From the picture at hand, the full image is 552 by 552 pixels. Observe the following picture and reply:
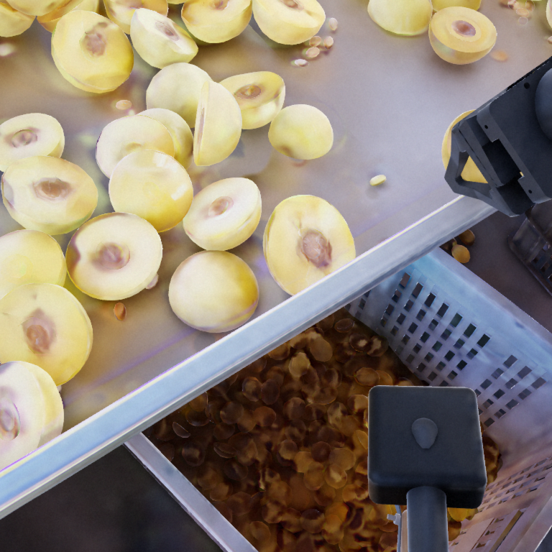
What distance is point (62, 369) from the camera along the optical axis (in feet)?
1.429

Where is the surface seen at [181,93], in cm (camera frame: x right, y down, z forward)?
(-8.3, -15.9, 55.8)

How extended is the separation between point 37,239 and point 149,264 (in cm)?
8.6

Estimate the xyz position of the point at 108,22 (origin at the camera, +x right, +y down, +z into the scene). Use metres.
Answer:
(-0.152, -0.230, 0.579)

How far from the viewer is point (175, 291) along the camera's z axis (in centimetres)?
47.5

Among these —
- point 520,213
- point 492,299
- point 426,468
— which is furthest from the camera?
point 492,299

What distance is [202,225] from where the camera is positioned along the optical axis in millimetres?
494

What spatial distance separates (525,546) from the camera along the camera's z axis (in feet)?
1.743

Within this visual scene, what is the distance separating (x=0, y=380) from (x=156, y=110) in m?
0.254

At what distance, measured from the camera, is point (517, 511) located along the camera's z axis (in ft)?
1.962

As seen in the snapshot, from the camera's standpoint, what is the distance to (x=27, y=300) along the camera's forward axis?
432 millimetres

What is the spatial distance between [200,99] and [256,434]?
0.422 m

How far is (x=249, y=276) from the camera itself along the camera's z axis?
0.483 meters

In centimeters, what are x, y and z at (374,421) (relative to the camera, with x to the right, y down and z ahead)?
(3.8, 5.6, 24.4)

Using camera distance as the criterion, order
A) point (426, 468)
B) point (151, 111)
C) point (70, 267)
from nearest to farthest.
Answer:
point (426, 468) < point (70, 267) < point (151, 111)

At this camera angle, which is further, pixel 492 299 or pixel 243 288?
pixel 492 299

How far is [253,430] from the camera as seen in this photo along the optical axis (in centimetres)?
77.3

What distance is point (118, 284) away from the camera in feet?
1.518

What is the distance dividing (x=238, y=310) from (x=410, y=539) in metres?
0.268

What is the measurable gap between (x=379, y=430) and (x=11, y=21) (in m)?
0.530

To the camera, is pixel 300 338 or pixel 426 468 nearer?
pixel 426 468

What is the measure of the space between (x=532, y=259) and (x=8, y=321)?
2.570 ft

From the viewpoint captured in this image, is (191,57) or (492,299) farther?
(492,299)
